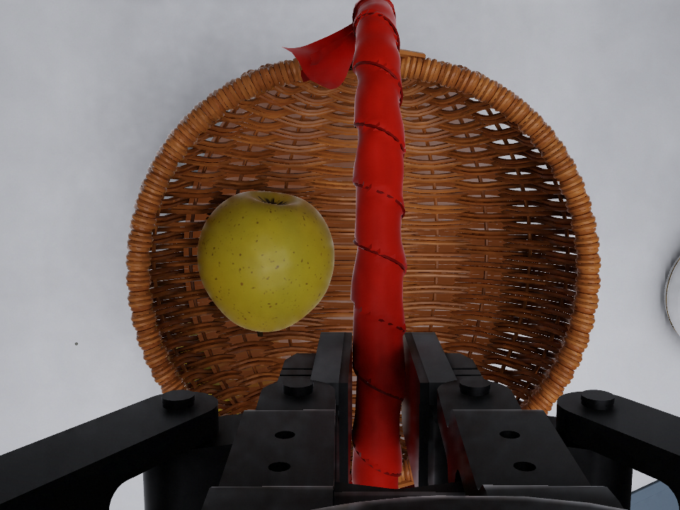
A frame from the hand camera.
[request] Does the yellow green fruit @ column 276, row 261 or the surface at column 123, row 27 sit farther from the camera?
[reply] The more distant is the surface at column 123, row 27.
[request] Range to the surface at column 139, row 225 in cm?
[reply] 27.8 cm, roughly.
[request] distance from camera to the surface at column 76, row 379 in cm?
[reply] The depth is 42.0 cm.
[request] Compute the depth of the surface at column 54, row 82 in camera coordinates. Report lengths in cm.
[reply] Roughly 39.3 cm.
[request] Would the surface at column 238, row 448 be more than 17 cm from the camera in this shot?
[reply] no
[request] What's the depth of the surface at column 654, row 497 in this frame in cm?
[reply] Around 53.6 cm.
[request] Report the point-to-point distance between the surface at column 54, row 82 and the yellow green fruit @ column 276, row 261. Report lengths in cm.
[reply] Somewhere around 17.3 cm.
